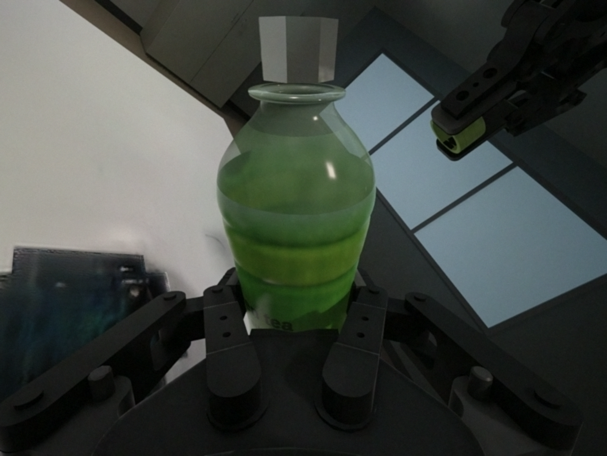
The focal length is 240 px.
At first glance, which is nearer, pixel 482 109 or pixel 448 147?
pixel 482 109

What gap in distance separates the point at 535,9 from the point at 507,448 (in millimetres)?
172

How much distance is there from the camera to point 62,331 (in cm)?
19.2

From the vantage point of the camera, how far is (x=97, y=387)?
0.064m

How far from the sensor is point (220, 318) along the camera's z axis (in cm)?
8.2

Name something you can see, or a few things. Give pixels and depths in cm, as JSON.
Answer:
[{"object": "green bottle", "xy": [287, 225], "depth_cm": 7.7}]

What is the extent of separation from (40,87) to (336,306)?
473 millimetres

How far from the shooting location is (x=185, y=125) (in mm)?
583

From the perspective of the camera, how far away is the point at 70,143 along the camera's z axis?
304 millimetres

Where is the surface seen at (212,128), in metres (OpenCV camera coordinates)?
(-0.264, -0.288, 0.706)

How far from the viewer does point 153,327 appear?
8.7cm

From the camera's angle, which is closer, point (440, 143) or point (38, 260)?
point (440, 143)

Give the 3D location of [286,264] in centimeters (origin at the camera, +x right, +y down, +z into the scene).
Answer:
(-0.6, 1.3, 8.8)

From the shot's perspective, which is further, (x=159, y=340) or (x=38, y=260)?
(x=38, y=260)

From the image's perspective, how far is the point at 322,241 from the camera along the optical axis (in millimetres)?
81

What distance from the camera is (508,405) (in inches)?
2.45

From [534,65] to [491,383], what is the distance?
6.06 inches

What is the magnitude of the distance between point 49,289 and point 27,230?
0.198 feet
